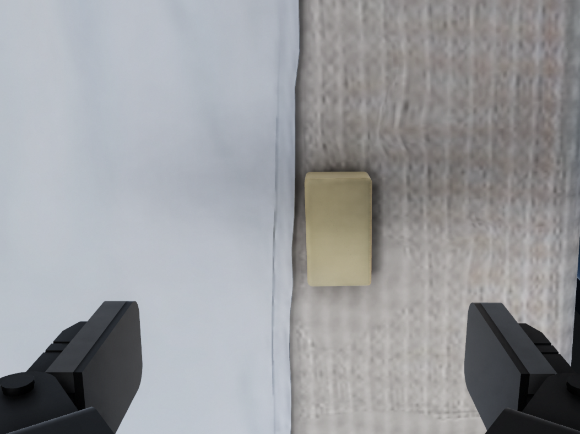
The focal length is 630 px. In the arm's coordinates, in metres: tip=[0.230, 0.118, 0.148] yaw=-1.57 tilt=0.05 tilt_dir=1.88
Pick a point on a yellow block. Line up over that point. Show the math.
Yellow block: pixel (333, 236)
Where the gripper would land: (316, 234)
Offset right in the image: about 0.006 m
Offset up in the image: about 0.000 m
Image right, in the arm's axes = (cos(yaw), sin(yaw)) = (cos(-1.57), sin(-1.57)) = (0.001, -1.000)
Image up, in the arm's axes = (-sin(yaw), cos(yaw)) = (1.000, 0.001)
Move = offset right * image right + offset up * image up = 0.006 * (0.001, -1.000) + 0.000 * (1.000, 0.001) = (0.000, -0.006) m
New position = tip + move = (0.230, 0.118) + (0.000, -0.006) = (0.230, 0.112) m
Length of the move = sqrt(0.000^2 + (-0.006)^2) = 0.006 m
Lined up already (within 0.02 m)? 0.006 < 0.02, so yes
